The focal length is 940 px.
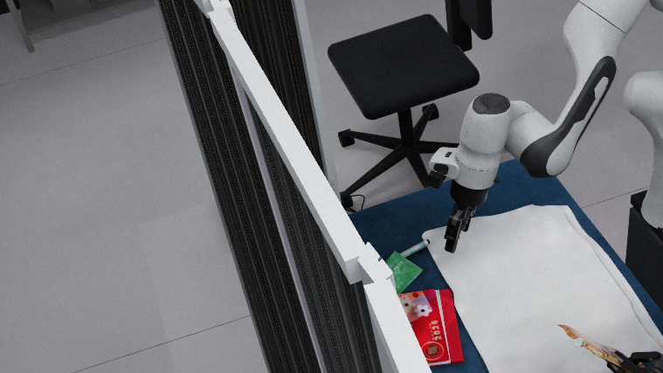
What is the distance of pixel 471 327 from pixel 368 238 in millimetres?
386

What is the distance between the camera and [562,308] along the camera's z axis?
2.080 m

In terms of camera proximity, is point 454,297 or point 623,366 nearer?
point 623,366

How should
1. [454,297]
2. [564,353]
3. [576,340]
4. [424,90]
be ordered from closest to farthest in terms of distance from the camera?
[576,340]
[564,353]
[454,297]
[424,90]

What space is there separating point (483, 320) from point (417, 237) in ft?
1.030

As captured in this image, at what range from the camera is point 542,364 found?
197.5cm

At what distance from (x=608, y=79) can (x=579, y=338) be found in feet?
1.579

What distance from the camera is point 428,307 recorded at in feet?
7.013

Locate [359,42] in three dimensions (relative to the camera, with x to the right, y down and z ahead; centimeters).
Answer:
(10.1, -51.4, 334.1)

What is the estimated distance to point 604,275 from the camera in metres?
2.126

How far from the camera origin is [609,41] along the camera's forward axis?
1727 millimetres

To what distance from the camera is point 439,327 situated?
2090 millimetres

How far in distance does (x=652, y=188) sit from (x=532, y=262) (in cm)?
32.5

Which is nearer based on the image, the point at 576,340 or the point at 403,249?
the point at 576,340

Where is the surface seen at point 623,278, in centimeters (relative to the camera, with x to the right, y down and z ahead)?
(66.5, 20.9, 212.5)

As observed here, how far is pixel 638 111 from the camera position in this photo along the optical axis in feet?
6.613

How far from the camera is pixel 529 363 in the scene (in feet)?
6.490
